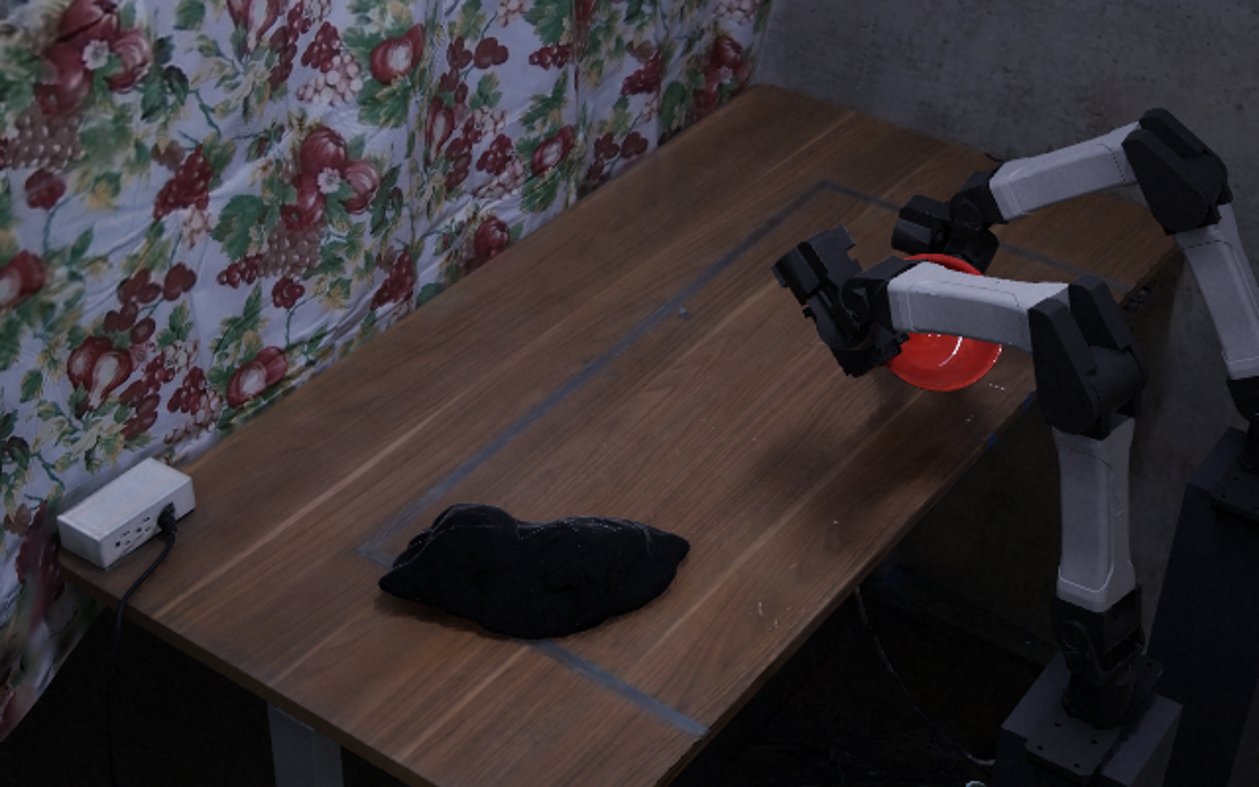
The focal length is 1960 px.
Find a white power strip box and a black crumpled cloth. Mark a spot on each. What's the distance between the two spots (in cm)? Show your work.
White power strip box: at (152, 488), depth ≈ 220.7 cm
Black crumpled cloth: at (599, 555), depth ≈ 208.8 cm
Difference across the image ≈ 50.8 cm
Depth difference = 220.7 - 208.8 = 11.9 cm
Distance = √(difference across the image² + depth difference²) = √(50.8² + 11.9²) = 52.2 cm
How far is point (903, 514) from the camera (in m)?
2.276
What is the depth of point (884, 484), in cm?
232.0
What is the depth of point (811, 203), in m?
2.853
